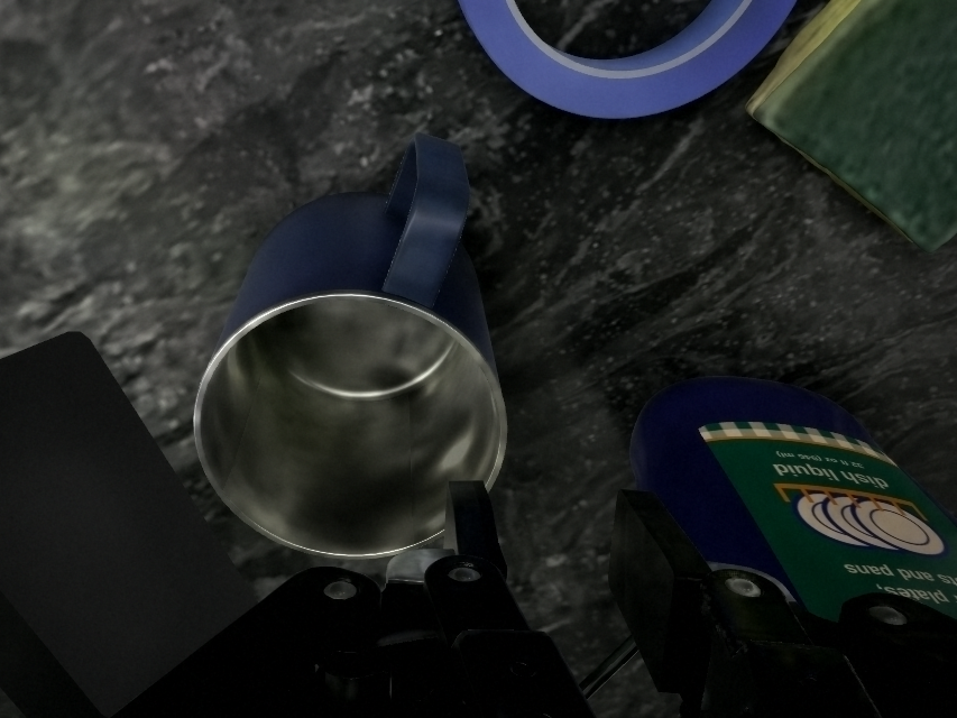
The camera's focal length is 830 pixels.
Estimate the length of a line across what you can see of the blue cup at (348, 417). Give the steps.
Actual size ≈ 11.9 cm
Opposite edges: (313, 200), (371, 558)
Size in pixels = √((371 - 313)² + (558 - 200)²) = 363 px
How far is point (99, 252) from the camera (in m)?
0.31
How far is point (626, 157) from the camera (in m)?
0.29
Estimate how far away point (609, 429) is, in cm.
34.3
